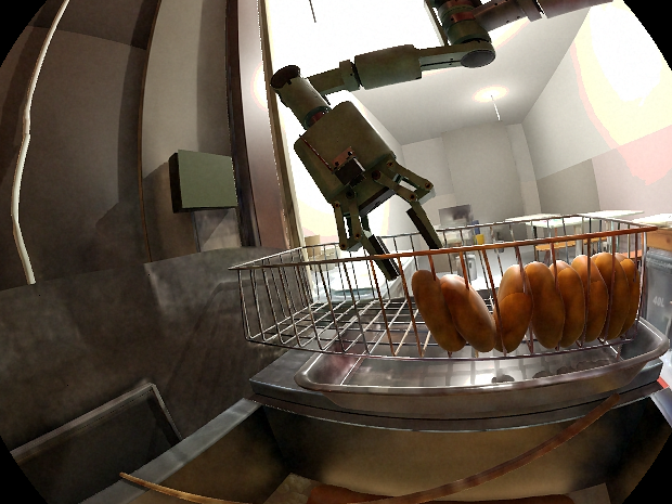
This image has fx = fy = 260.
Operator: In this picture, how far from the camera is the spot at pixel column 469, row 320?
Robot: The camera is 19.1 centimetres from the spot at pixel column 469, row 320.
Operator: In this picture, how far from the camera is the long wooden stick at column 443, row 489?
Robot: The camera is 12.0 centimetres from the long wooden stick at column 443, row 489.
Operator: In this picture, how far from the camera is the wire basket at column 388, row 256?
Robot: The camera is 24.4 centimetres from the wire basket at column 388, row 256.
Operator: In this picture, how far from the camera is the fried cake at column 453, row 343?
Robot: The camera is 20.6 centimetres from the fried cake at column 453, row 343.
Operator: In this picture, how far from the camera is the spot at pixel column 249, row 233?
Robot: The camera is 60.5 centimetres from the spot at pixel column 249, row 233.
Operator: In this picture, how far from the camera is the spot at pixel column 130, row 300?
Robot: The camera is 24.8 centimetres from the spot at pixel column 130, row 300.
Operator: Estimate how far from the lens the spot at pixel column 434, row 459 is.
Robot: Maybe 19.6 centimetres.
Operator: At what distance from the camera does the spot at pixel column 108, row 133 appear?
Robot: The spot at pixel column 108, row 133 sits about 32.2 centimetres away.
